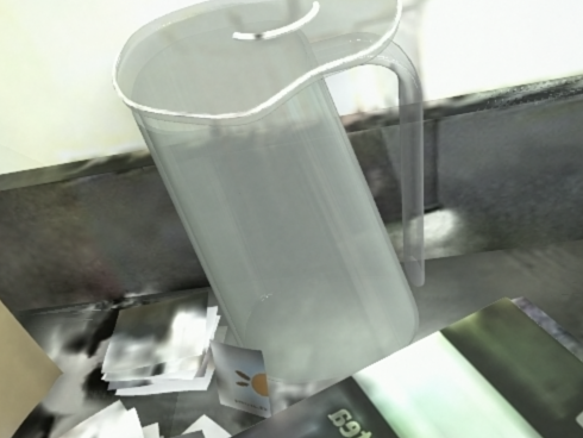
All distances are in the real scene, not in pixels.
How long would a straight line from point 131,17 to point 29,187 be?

Approx. 0.12 m

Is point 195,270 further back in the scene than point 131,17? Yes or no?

Yes

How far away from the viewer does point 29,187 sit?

Approx. 0.44 m

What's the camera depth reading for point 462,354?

Approx. 0.28 m

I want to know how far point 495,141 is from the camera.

Approx. 0.41 m

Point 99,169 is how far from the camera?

Approx. 0.44 m

